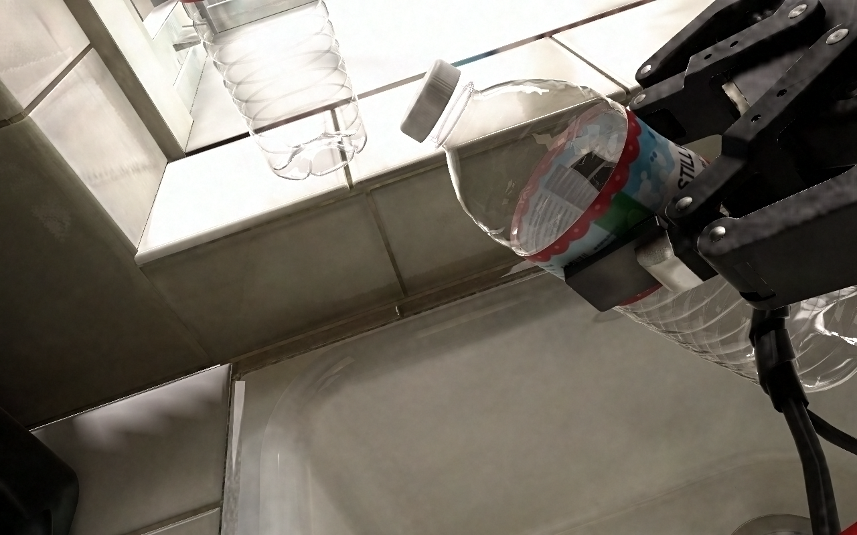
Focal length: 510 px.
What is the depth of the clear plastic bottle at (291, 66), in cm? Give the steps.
Real size ≈ 6.1 cm
Opposite edges: (231, 99), (338, 42)
Size in the image = √((338 - 231)² + (99 - 42)²) = 121 px
Depth = focal length · real size / size in the image = 510 · 6.1 / 121 = 25.7 cm
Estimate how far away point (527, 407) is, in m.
0.346
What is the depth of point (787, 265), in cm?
12.6
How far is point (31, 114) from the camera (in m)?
0.222
